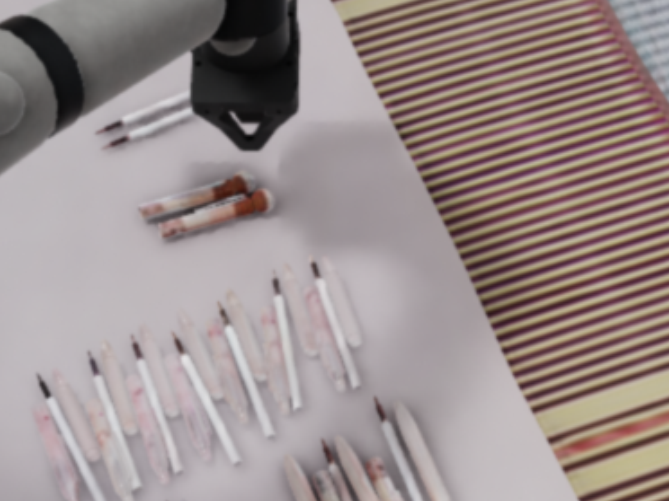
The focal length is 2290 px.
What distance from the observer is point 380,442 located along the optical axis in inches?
57.20

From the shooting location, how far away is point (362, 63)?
5.337 feet

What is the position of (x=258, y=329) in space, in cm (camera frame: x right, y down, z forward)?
(-5.0, 5.2, 150.3)

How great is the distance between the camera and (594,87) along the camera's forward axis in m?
1.615

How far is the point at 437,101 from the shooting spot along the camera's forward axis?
5.273ft

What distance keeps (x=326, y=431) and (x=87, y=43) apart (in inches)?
14.95

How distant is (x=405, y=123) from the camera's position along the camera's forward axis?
159.8cm

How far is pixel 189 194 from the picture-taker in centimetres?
155.1

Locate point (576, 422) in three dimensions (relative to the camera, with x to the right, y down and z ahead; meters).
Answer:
(0.155, 0.111, 1.461)

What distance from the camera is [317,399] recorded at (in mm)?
1471

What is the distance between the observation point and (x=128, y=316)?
1.508 m

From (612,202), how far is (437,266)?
0.132 meters

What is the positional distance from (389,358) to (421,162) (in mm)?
161

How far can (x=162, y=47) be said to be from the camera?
1.216 m

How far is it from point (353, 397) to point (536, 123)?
0.257m

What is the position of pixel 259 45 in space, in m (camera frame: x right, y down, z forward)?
(-0.046, -0.126, 1.410)
